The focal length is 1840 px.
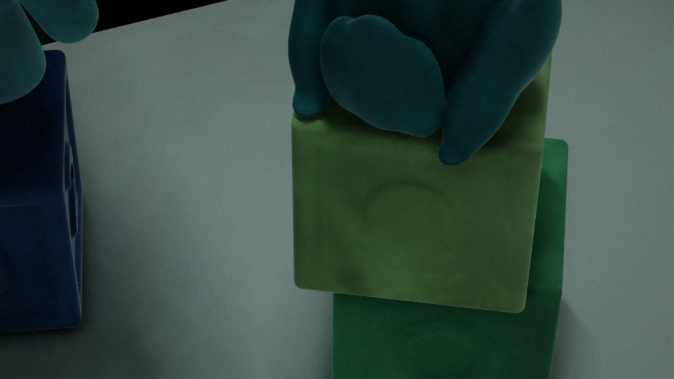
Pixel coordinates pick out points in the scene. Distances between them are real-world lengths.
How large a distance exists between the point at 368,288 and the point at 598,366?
0.09 m

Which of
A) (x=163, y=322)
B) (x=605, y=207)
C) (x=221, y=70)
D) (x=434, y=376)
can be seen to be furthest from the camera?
(x=221, y=70)

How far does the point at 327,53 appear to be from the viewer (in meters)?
0.38

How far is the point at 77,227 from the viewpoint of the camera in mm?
511

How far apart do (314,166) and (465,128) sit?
0.04 meters

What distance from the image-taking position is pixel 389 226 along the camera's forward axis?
0.41 m

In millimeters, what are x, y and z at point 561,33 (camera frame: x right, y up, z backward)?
(71, 49, -583)

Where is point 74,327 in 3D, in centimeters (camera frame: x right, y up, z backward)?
(-7.0, -3.7, -49.3)

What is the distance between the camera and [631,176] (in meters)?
0.54

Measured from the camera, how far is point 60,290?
48.0 centimetres

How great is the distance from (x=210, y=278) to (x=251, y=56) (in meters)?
0.10

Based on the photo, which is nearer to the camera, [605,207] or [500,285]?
[500,285]

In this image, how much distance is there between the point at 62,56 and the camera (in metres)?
0.49

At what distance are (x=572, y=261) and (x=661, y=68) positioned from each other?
0.09m

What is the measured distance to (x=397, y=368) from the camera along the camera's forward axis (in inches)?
17.98

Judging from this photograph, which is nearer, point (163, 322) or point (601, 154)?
point (163, 322)

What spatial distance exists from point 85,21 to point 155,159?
11.7cm

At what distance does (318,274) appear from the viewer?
1.396ft

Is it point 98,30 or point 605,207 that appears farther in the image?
point 98,30

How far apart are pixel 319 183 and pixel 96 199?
0.458 feet

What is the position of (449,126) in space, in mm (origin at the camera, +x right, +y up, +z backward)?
(23, 13, -379)

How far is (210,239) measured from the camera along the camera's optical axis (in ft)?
1.70

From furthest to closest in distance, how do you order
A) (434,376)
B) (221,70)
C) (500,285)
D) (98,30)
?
(98,30) → (221,70) → (434,376) → (500,285)
